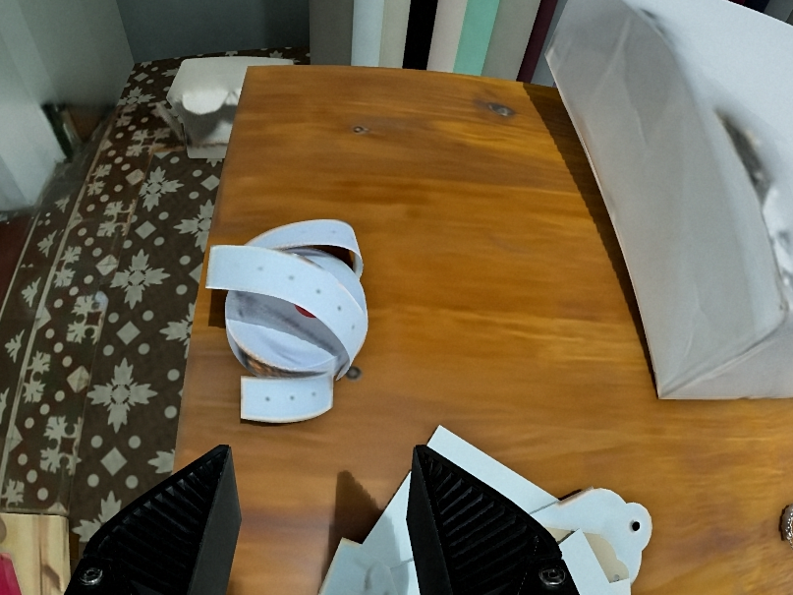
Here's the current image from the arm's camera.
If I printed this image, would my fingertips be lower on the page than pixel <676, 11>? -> Yes.
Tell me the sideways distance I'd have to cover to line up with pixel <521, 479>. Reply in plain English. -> My estimate is 9.2 cm right.
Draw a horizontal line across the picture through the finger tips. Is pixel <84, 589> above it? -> No.
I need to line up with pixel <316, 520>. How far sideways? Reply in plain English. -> 0.4 cm left, more or less.
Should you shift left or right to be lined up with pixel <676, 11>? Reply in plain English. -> The answer is right.
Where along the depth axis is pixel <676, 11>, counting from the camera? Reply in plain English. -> I'd estimate 20.1 cm.
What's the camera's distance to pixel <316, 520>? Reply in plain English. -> Roughly 20.6 cm from the viewpoint.
